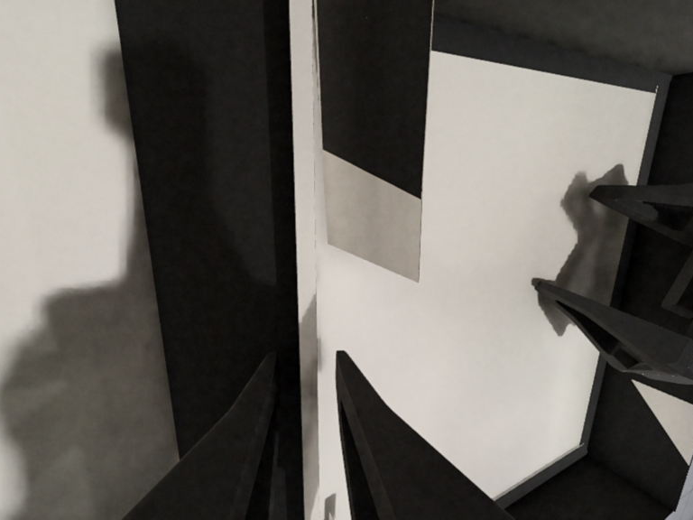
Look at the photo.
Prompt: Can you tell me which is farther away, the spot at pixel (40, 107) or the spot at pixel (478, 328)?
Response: spot at pixel (478, 328)

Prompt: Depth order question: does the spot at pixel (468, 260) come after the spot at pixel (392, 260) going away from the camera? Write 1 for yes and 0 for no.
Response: 1

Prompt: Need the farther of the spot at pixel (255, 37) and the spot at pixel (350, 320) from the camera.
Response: spot at pixel (350, 320)

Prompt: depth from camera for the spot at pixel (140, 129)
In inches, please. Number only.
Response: 4.1

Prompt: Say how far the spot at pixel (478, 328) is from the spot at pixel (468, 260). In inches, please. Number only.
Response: 2.1

